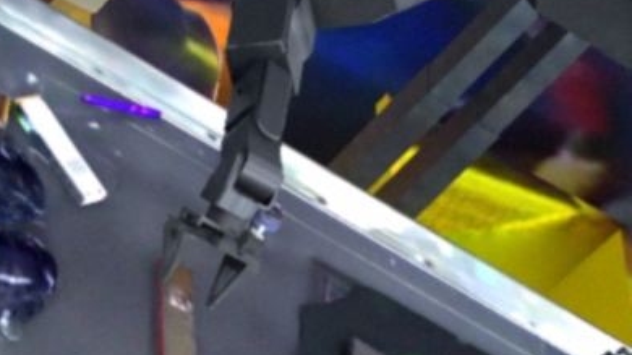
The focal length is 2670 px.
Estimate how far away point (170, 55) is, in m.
4.836
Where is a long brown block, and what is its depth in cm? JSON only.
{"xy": [174, 292], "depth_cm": 352.6}
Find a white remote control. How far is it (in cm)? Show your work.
Location: (42, 120)
Edges: (22, 97), (94, 202)
Size in the image = √((94 − 22)² + (202 − 97)²) = 127 px
Physical size ≈ 17.6 cm
Depth = focal length × physical size ÷ size in the image = 2670 × 17.6 ÷ 127 = 370.0 cm
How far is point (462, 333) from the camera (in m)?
3.888
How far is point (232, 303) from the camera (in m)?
3.613
